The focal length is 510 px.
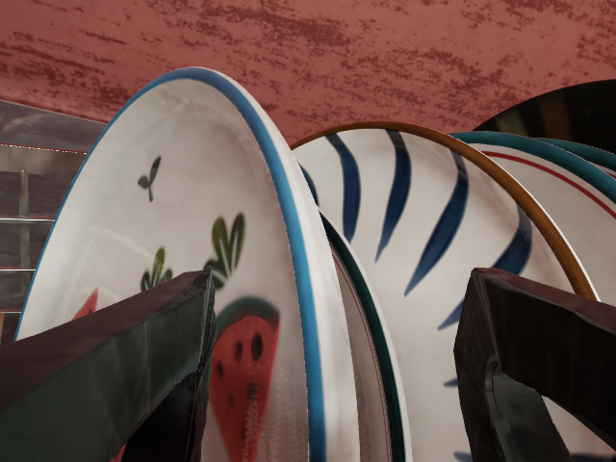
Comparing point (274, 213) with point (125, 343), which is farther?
point (274, 213)

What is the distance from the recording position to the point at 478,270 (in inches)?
2.73

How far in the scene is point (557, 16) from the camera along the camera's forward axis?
0.451m

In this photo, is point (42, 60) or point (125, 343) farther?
point (42, 60)

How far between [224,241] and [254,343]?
29 millimetres

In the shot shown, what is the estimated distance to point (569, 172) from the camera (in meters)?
0.148

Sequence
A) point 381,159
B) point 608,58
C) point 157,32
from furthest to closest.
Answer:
point 608,58 > point 157,32 > point 381,159

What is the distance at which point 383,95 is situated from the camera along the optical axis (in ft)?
1.592

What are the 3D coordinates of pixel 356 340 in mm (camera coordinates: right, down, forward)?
(11, 26, 119)

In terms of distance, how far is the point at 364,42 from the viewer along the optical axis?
0.448m

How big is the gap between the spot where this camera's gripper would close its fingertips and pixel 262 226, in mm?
35

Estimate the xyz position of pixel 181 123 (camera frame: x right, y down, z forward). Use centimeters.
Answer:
(-3.7, -3.1, 14.7)

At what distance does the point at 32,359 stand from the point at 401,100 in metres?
0.490

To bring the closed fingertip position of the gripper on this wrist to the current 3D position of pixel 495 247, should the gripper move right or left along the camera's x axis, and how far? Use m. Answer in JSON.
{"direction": "right", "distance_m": 0.044}

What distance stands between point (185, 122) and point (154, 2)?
0.317m

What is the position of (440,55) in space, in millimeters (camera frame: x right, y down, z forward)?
(121, -161, 463)

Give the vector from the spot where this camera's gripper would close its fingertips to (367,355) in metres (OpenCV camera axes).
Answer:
(0.009, 0.016, 0.039)

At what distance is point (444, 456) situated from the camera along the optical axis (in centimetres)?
12.8

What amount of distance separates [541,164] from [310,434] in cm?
12.9

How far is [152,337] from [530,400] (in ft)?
0.152

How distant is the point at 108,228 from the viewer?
188 mm

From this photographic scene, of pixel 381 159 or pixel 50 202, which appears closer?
pixel 381 159

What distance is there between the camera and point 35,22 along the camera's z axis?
0.411m

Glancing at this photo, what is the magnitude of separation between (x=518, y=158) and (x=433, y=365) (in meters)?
0.075

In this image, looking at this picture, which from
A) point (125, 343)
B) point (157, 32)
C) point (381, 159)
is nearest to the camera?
point (125, 343)

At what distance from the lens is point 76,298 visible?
20.0 cm

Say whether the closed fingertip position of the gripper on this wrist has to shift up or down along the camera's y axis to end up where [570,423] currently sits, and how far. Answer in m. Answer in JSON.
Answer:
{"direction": "down", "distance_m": 0.029}
